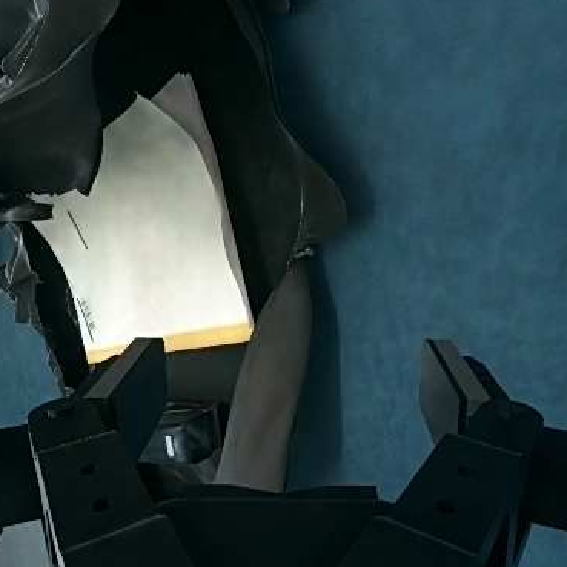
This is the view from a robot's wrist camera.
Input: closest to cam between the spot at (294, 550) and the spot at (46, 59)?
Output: The spot at (294, 550)
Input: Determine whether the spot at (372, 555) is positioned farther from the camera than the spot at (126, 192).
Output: No
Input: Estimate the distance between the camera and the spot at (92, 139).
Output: 15.7 cm
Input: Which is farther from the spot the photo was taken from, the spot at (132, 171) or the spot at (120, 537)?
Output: The spot at (132, 171)
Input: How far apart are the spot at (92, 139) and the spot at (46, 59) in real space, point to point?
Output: 6.1 cm
